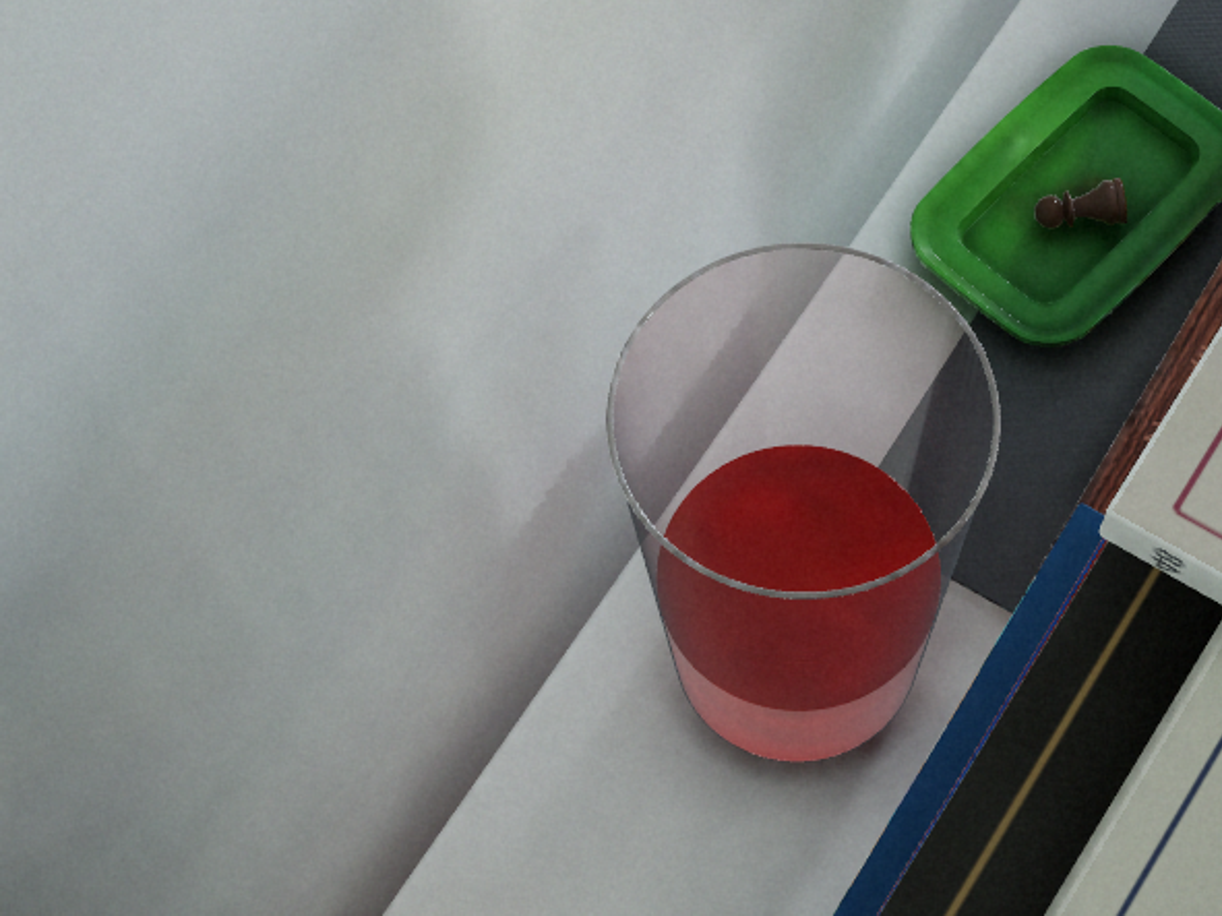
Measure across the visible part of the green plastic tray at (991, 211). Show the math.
True size ≈ 7.4 cm
Edges: (1004, 118), (1155, 269)
Size in the image = sqrt((1155 - 1004)^2 + (269 - 118)^2) = 214 px
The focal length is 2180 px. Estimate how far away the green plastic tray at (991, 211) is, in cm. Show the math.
Depth = focal length * true size / size in the image = 2180 * 7.4 / 214 = 75.4 cm
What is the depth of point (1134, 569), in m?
0.378
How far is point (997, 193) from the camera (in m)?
0.723
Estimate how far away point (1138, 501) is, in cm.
32.8
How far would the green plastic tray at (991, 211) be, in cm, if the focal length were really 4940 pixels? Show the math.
Depth = focal length * true size / size in the image = 4940 * 7.4 / 214 = 170.8 cm
